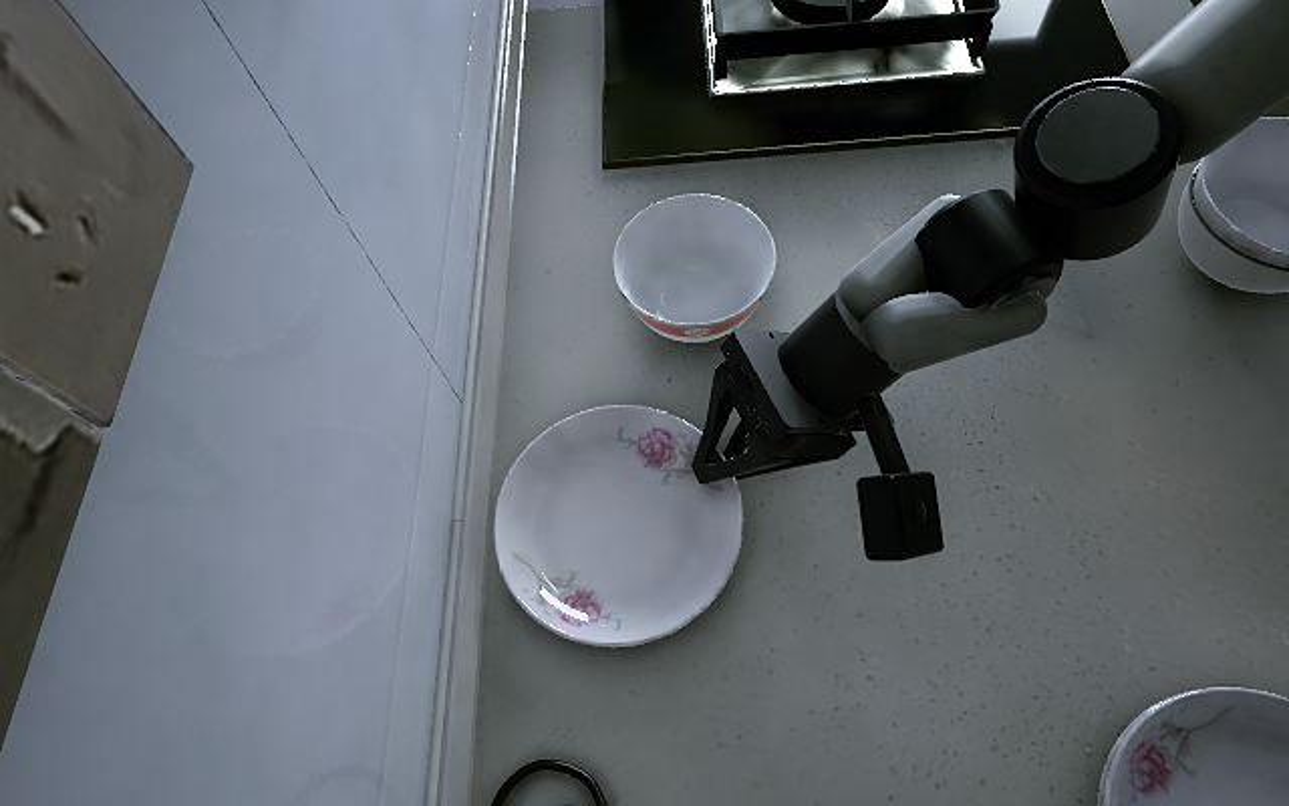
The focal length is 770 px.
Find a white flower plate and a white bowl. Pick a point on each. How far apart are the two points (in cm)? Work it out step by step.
White flower plate: at (629, 579), depth ≈ 47.2 cm
White bowl: at (1239, 277), depth ≈ 49.9 cm
Gap across the image ≈ 43.5 cm
Depth gap = 49.9 - 47.2 = 2.7 cm
Total distance = √(gap across the image² + depth gap²) = √(43.5² + 2.7²) = 43.6 cm
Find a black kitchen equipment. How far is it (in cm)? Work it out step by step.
Location: (973, 17)
Edge pixels: (717, 40), (988, 40)
Size in the image = 988 - 717 = 271 px
True size ≈ 21.3 cm
Distance from the camera = focal length × true size / size in the image = 770 × 21.3 / 271 = 60.5 cm
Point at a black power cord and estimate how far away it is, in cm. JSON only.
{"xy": [560, 768], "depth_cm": 42.7}
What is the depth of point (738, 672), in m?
0.449
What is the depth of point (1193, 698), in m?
0.393
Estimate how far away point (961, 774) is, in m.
0.415
